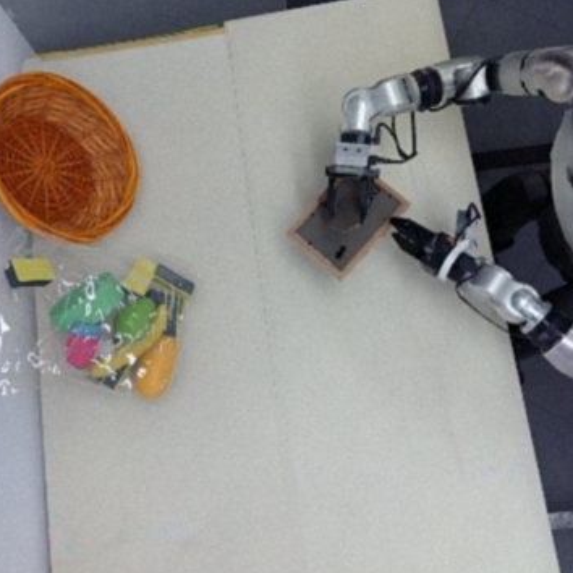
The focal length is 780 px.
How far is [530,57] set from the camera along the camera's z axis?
1120 millimetres

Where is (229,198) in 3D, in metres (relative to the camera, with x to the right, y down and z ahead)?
(-0.104, -0.159, 1.397)

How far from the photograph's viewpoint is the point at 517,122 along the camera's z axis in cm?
219.7

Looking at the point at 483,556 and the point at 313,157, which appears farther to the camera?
the point at 313,157

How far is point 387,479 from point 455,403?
6.63 inches

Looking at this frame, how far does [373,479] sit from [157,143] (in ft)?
2.34

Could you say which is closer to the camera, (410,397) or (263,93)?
(410,397)

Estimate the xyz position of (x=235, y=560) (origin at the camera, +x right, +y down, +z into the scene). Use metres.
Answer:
(-0.083, 0.447, 1.266)

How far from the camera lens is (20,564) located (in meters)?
1.19

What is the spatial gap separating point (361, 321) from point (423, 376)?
138 mm

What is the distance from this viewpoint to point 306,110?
4.664 feet

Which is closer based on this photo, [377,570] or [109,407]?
[377,570]

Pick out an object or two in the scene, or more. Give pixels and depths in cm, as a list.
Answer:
- orange wicker basket (86, 185): 140.3 cm

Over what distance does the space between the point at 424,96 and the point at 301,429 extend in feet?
1.89

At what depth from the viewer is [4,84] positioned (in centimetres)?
124.0

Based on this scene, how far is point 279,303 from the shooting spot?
1350 millimetres

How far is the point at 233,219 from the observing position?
4.555 feet

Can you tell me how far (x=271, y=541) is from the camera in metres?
1.27
